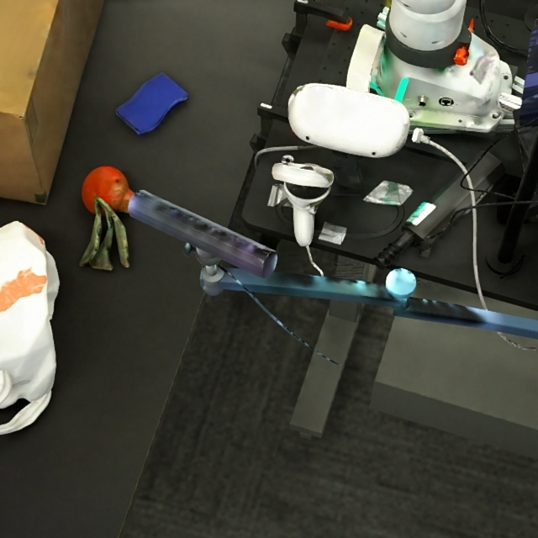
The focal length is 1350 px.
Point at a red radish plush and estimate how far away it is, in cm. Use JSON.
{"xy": [100, 194], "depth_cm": 222.0}
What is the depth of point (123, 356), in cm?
214.9
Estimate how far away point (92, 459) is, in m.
2.067
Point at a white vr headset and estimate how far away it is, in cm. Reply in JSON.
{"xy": [326, 125], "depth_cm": 193.3}
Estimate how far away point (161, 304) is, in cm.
219.3
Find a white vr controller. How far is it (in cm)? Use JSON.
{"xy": [300, 187], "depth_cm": 202.0}
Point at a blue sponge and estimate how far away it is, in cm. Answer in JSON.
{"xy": [155, 94], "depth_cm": 236.7}
